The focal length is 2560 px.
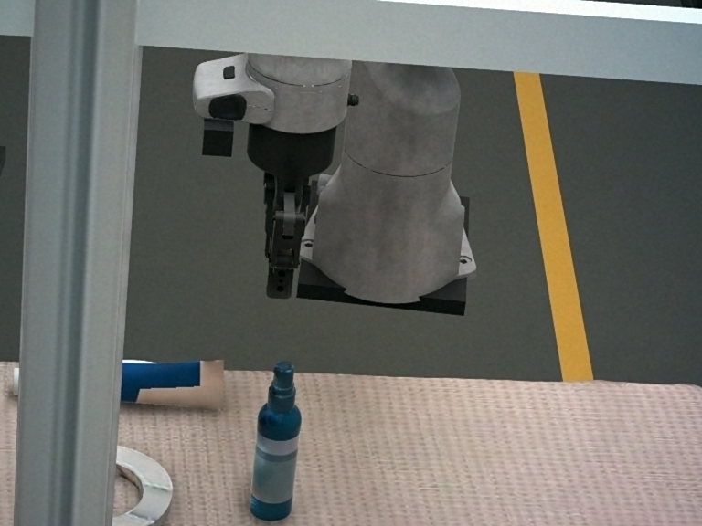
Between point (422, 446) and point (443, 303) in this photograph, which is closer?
point (422, 446)

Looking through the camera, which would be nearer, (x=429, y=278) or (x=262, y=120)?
(x=262, y=120)

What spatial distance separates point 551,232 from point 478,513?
1.722m

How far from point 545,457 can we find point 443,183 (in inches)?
12.28

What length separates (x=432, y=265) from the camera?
2572mm

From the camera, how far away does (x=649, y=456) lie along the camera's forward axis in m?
2.410

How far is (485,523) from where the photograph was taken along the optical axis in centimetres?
230.2

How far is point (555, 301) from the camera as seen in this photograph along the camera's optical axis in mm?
3837

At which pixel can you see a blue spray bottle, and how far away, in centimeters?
[263,494], 225.9 centimeters

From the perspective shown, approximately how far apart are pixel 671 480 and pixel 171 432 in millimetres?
467

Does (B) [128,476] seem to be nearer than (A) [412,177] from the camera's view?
Yes

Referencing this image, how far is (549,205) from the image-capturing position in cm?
406.8

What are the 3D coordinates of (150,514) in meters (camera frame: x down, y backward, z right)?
(0.221, -2.249, -0.176)

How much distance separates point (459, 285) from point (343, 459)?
0.308m

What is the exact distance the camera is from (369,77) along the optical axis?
2456 millimetres

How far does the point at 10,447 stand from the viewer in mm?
2331

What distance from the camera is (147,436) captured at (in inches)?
93.08

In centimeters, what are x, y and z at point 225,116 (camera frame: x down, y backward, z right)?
(-12.3, -214.6, -10.5)
